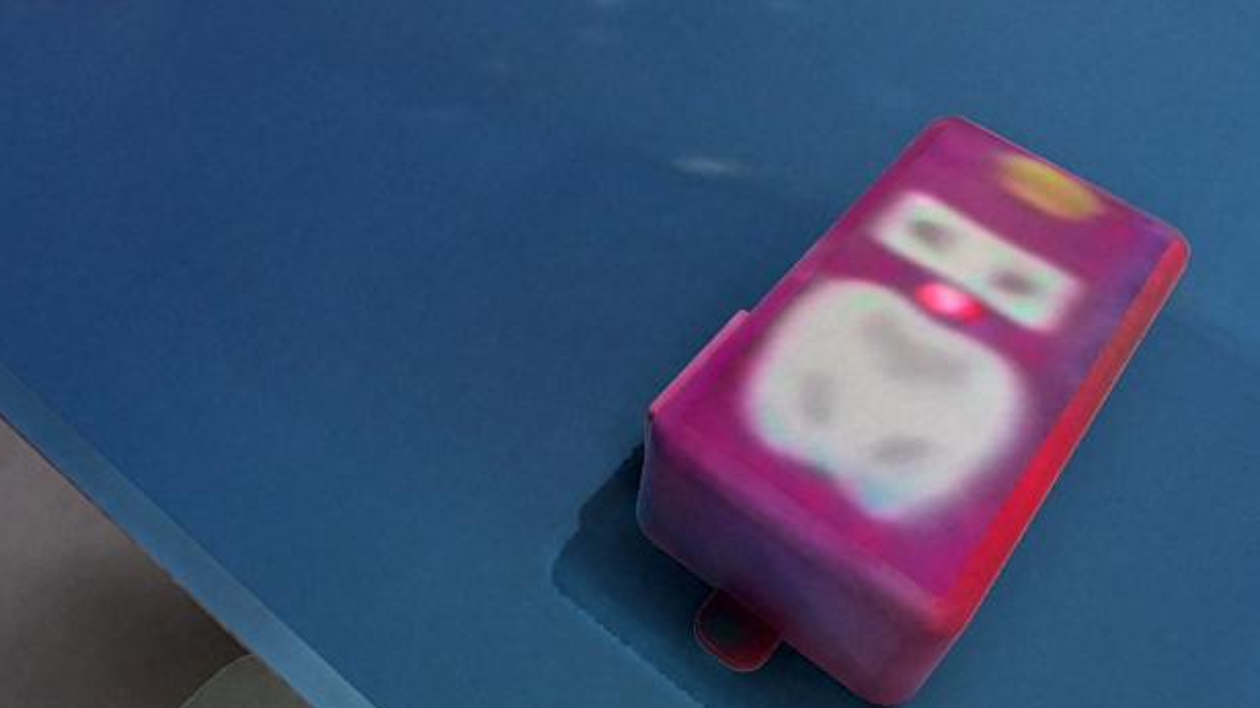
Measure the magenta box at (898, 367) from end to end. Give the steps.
True size ≈ 11.1 cm
Edge pixels: (719, 660), (1030, 152)
Size in pixels = √((1030 − 719)² + (660 − 152)²) = 596 px
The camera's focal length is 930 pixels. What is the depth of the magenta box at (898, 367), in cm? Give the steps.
Depth = focal length × true size / size in pixels = 930 × 11.1 / 596 = 17.3 cm
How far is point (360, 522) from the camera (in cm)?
16.8
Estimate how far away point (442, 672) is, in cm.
15.4
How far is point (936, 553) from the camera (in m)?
0.133
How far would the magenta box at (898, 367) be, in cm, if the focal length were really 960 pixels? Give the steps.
Depth = focal length × true size / size in pixels = 960 × 11.1 / 596 = 17.9 cm
